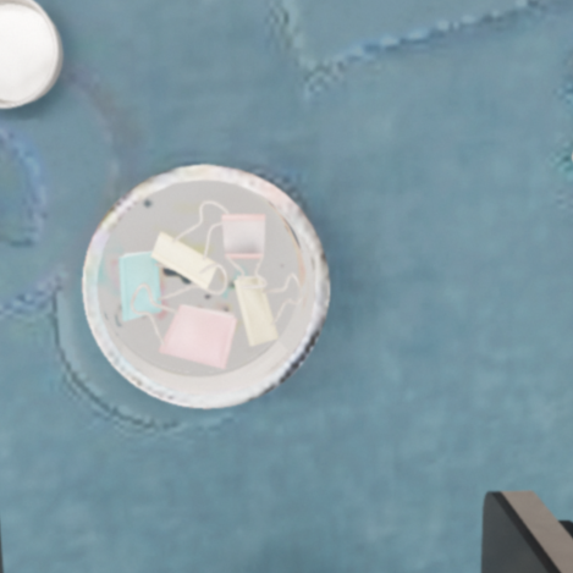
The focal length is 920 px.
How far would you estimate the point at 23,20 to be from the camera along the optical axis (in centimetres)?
42.0

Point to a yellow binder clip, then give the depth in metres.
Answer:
[183,259], 0.431 metres

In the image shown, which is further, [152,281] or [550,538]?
[152,281]

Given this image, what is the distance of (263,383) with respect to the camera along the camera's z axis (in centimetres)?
39.4

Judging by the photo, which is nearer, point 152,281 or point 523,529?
point 523,529

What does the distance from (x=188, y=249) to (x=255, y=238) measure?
3.2cm

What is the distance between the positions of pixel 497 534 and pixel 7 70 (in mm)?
353

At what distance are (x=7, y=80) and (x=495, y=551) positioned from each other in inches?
13.87

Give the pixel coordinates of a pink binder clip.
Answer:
[236,229]

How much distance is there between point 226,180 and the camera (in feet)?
1.245

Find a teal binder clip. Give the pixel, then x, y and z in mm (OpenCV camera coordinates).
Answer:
(148, 273), at (-65, -6, 434)

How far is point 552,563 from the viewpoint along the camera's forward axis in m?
0.119

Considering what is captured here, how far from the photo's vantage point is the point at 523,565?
0.417 ft

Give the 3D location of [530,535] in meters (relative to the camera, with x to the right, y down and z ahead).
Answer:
(0.034, 0.034, 0.128)

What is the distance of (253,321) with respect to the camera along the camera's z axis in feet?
1.423

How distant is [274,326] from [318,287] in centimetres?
6.0

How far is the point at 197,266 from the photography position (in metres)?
0.432

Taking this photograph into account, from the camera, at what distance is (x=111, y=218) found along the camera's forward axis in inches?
14.97

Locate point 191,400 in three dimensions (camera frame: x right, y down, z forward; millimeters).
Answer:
(-41, 49, 394)
